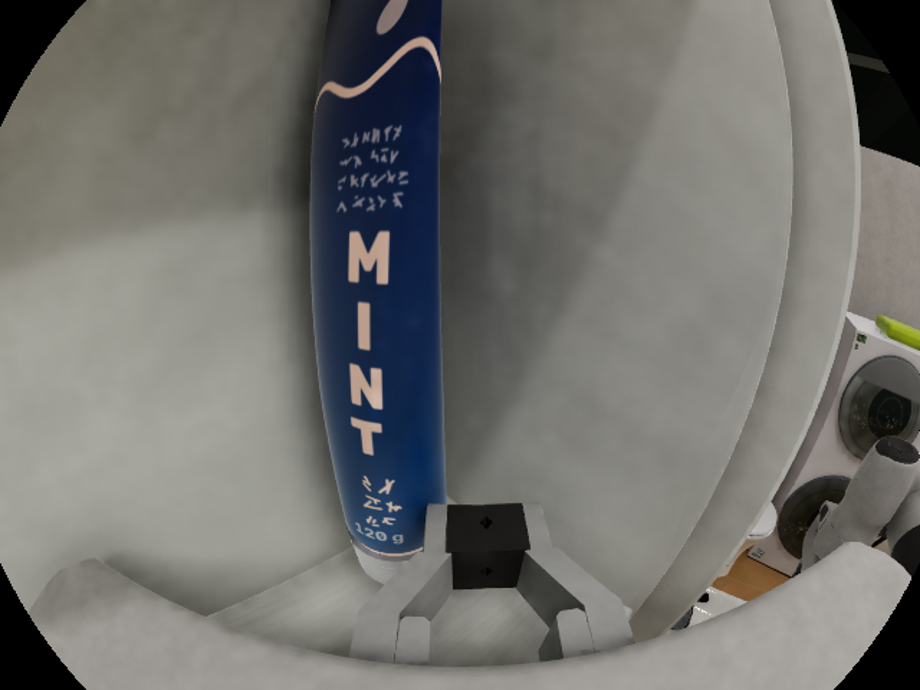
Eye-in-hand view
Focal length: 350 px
Question: How much should the claw move across and up or down to aim at pixel <557, 347>? Round it.
Answer: right: 2 cm and up: 4 cm

Question: In image terms, is pixel <283, 71> left of the end effector?
Answer: yes

Question: How far must I translate sideways so my jaws align with pixel <558, 394>? Round it.
Answer: right: 2 cm

Question: Report the depth value at pixel <558, 394>. Round it.
Answer: 9 cm

Question: For alignment with pixel <283, 71>, how much vertical motion in the tool frame does the gripper need? Round it.
Answer: up: 12 cm

Question: 2.8 cm forward along the gripper axis — would that still leave it short of pixel <283, 71>?
Answer: no

